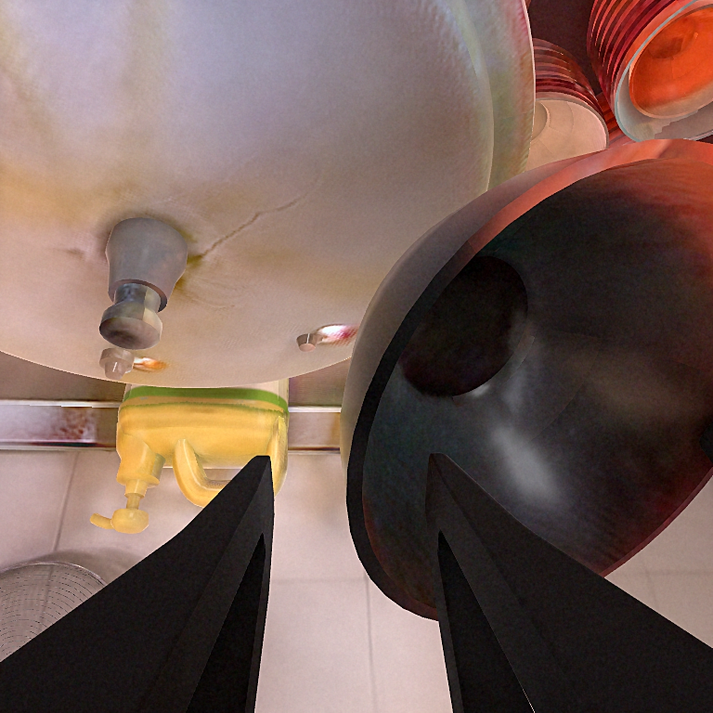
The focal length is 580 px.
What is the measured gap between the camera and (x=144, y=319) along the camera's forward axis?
19.2 centimetres

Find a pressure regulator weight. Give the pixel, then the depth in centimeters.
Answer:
[148,259], 20.2 centimeters

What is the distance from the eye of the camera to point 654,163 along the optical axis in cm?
11.1

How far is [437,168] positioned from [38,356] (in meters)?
0.227

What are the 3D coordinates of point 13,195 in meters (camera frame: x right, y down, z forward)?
(-0.119, -0.056, 0.200)

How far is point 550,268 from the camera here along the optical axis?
0.166 m

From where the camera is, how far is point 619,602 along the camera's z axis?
0.197ft

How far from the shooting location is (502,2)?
0.178 meters

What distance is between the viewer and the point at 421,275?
10.1 centimetres

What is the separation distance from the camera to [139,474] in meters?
0.492

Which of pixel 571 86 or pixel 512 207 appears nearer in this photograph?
pixel 512 207

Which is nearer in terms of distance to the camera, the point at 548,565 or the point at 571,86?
the point at 548,565

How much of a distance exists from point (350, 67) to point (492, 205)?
0.098 m

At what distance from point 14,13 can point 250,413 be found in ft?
1.271

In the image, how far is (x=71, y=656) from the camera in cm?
5.2

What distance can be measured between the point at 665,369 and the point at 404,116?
0.113 meters

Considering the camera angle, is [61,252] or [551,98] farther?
[551,98]

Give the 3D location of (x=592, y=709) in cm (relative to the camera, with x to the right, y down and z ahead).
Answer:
(1.9, 2.8, 4.6)
